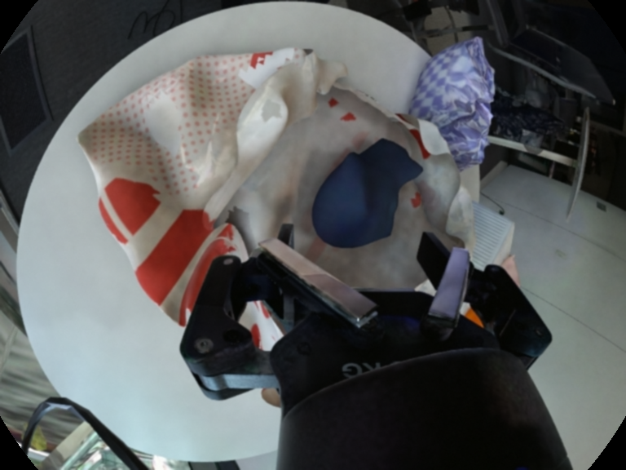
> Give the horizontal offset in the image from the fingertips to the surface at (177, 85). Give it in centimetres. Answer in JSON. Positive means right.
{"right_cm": -12.4}
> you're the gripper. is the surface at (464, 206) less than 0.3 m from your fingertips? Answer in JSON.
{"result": true}
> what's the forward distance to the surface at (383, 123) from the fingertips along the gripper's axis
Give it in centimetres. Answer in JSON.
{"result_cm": 17.2}
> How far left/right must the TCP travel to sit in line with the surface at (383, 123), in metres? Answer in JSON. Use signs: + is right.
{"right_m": 0.058}
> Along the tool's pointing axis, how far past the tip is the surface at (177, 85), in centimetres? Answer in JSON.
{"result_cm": 0.9}
